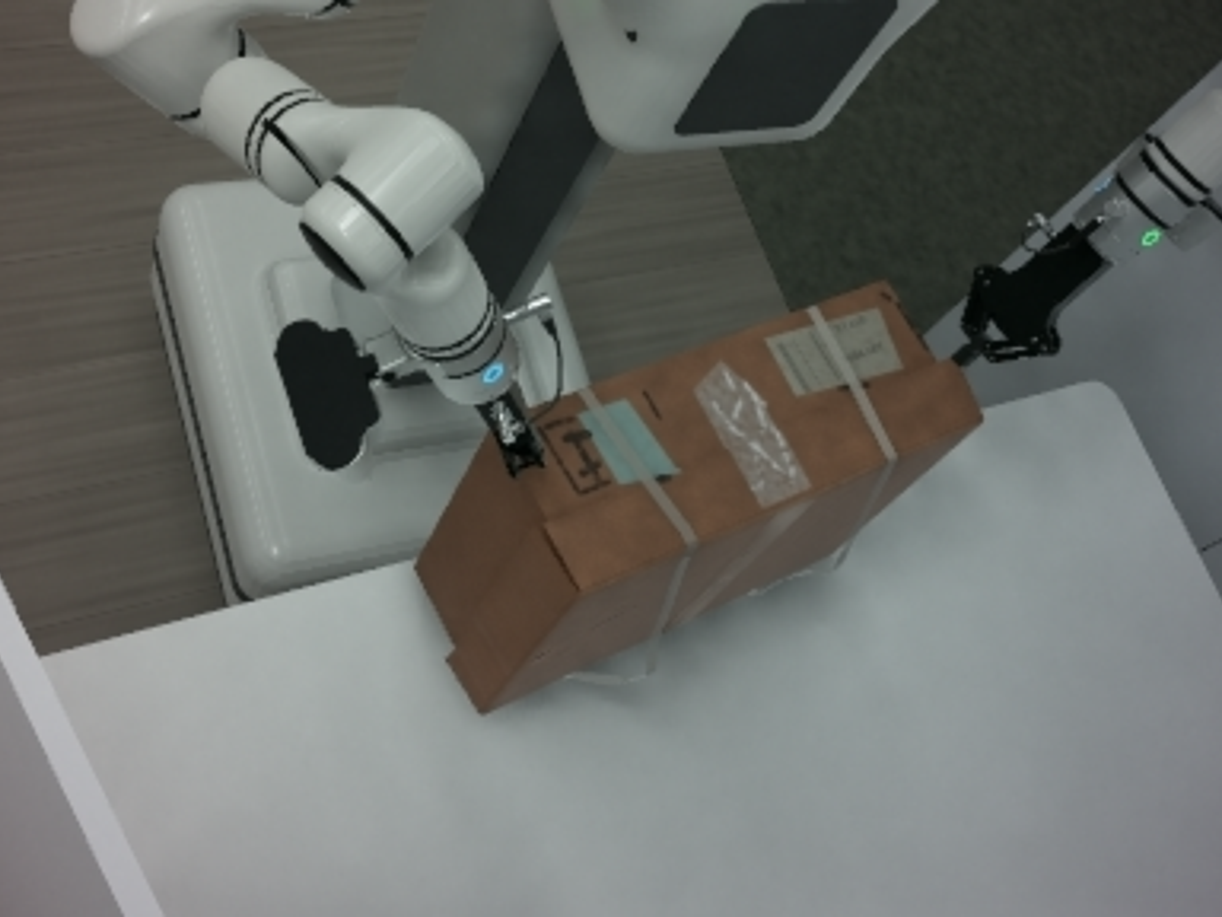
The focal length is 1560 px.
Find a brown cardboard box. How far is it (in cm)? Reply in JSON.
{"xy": [755, 440], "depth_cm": 117.9}
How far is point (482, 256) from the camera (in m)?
1.63
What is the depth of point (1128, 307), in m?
1.72
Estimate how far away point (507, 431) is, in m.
0.96
